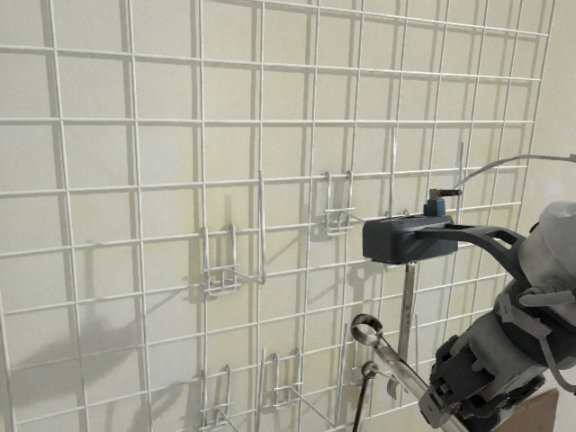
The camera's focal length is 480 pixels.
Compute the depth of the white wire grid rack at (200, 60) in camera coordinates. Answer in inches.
16.7 inches
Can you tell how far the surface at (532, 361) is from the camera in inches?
10.9 inches
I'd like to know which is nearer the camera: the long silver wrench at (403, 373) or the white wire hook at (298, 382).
The long silver wrench
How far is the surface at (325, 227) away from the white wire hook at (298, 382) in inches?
7.3 inches
